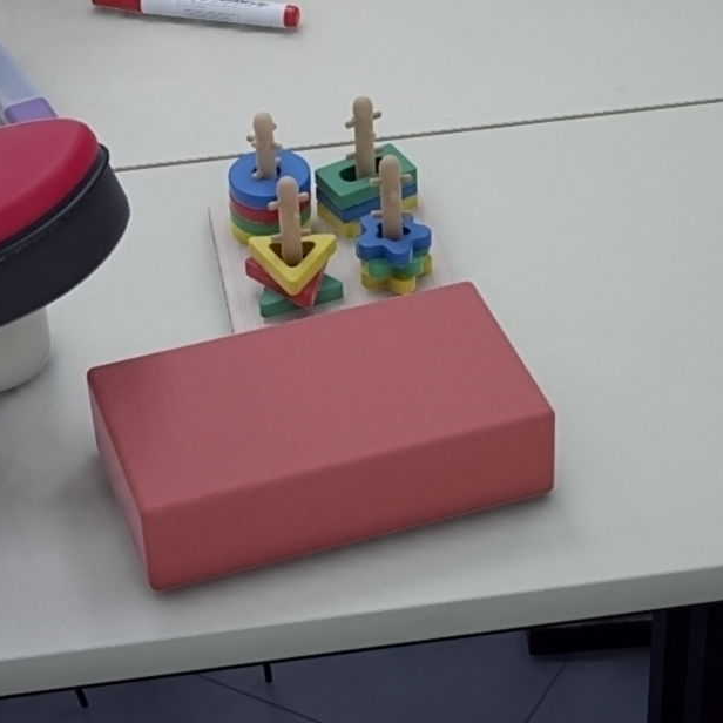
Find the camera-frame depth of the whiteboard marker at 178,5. ~1.46 metres
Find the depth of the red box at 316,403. ~1.08 metres
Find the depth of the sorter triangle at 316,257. ~1.19 metres
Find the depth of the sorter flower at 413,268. ~1.20 metres
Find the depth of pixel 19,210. ~1.02 metres
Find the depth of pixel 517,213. ~1.28 metres
